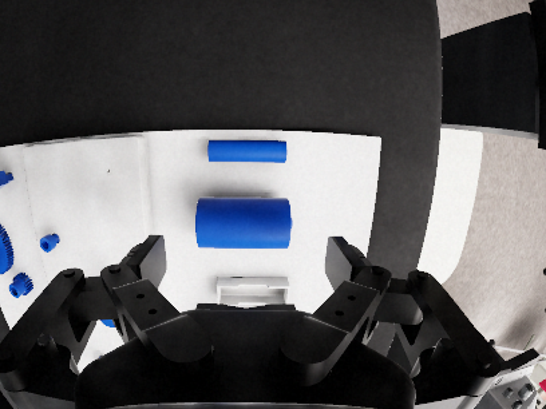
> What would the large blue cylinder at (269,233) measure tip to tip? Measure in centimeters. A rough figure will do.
The overall length of the large blue cylinder at (269,233) works out to 6 centimeters.
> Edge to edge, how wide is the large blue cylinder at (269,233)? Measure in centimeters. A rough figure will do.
Width-wise, the large blue cylinder at (269,233) comes in at 3 centimeters.
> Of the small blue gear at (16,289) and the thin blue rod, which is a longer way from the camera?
Of the small blue gear at (16,289) and the thin blue rod, the camera is farther from the small blue gear.
